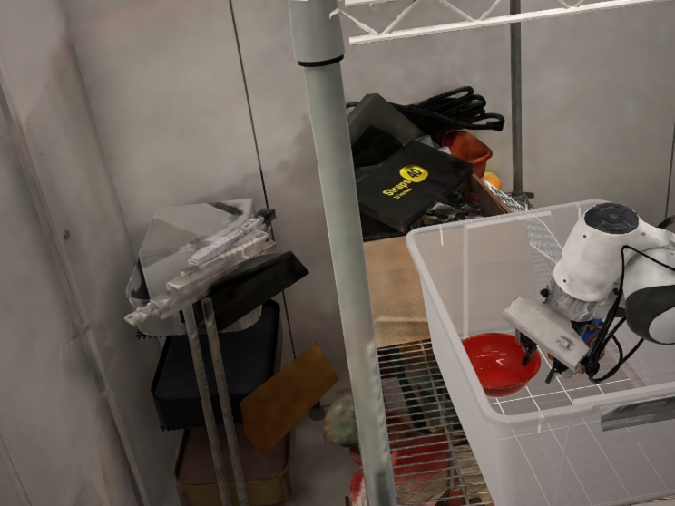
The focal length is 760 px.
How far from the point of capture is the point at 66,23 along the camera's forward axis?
185.6 centimetres

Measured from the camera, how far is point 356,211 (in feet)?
1.81

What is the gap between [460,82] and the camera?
1982mm

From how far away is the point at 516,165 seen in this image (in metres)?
2.00

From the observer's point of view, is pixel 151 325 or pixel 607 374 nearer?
pixel 607 374

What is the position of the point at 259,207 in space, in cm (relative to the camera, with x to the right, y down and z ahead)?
(-21.6, -12.8, 212.8)

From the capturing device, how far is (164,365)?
6.478ft

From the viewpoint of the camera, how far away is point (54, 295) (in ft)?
5.36

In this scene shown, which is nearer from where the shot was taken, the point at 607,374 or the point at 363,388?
the point at 363,388

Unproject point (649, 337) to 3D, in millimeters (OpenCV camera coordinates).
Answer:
(424, 116, 1041)

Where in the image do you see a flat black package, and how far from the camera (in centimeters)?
[399, 184], 157.3 centimeters

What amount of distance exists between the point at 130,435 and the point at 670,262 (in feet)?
4.72

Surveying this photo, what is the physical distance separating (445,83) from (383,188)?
0.55m

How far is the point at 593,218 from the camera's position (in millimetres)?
1065

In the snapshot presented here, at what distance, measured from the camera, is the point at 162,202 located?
210.9cm

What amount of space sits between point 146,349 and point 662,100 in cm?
157.9

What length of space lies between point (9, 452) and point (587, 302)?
3.363ft

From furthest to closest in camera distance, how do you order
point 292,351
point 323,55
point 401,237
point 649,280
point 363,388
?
point 292,351, point 401,237, point 649,280, point 363,388, point 323,55
